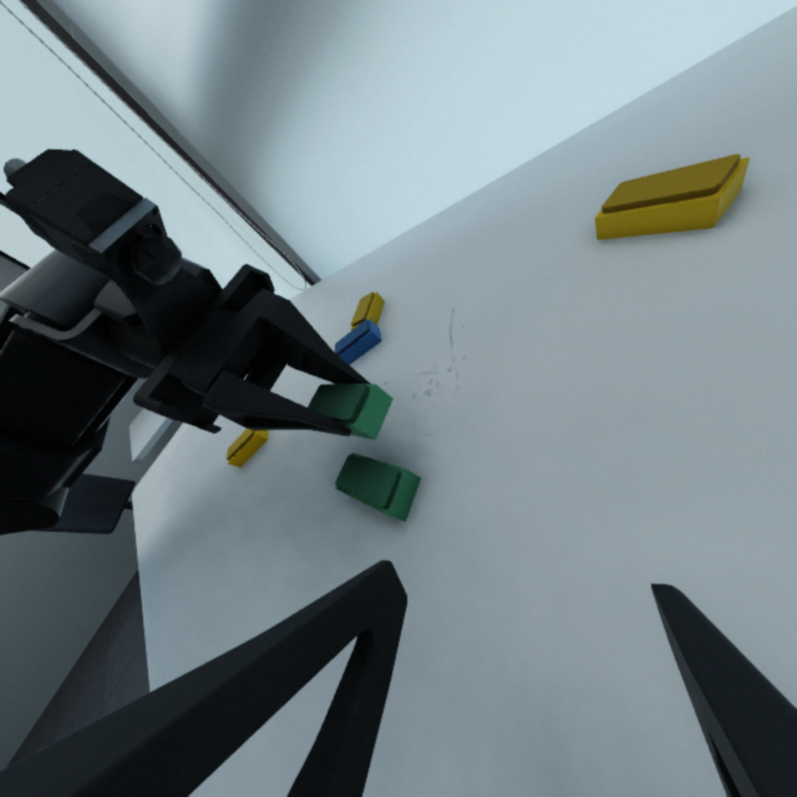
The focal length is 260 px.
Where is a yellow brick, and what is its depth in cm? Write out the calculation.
Location: (631, 199)
Edges: (666, 170), (680, 231)
Size in pixels = √((680 − 666)² + (231 − 170)²) = 63 px
Physical size ≈ 4.2 cm
Depth = focal length × physical size / size in pixels = 260 × 4.2 / 63 = 17.3 cm
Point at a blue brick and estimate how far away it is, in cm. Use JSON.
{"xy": [369, 330], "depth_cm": 31.9}
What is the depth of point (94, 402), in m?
0.217
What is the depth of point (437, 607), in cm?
13.9
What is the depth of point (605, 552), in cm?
11.2
